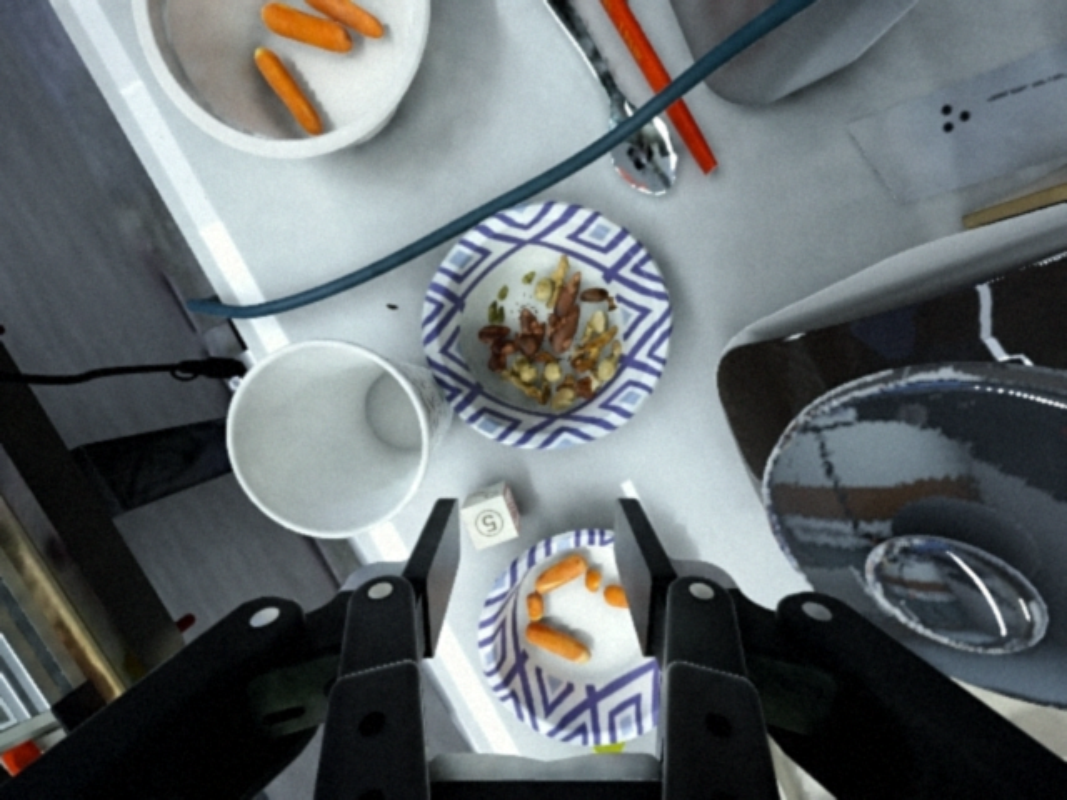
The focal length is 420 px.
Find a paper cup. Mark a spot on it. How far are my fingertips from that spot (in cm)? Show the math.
Where the fingertips would meet: at (538, 524), depth: about 12.8 cm
Paper cup: at (357, 430), depth: about 27.4 cm
Forward = object depth - fingertip depth = 27.4 - 12.8 = 14.6 cm
Right of the fingertips: about -11.7 cm
Down from the fingertips: about -1.8 cm
Straight-line distance = sqrt(forward^2 + right^2 + down^2) = sqrt(14.6^2 + (-11.7)^2 + (-1.8)^2) = 18.8 cm
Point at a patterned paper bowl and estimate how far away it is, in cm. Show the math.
Position in the image: (527, 252)
Opposite edges: (422, 325), (671, 325)
Span in the image = 671 - 422 = 249 px
Real span: about 15.1 cm
Depth = focal length * real span / span in the image = 420 * 15.1 / 249 = 25.5 cm
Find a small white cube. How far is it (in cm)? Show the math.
Position in the image: (495, 507)
Opposite edges: (481, 490), (501, 543)
Span in the image = sqrt((501 - 481)^2 + (543 - 490)^2) = 57 px
Real span: about 3.9 cm
Depth = focal length * real span / span in the image = 420 * 3.9 / 57 = 28.7 cm
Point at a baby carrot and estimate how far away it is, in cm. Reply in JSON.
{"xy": [339, 7], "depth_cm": 25.5}
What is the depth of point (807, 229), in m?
0.280
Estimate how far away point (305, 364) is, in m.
0.199
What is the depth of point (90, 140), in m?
1.089
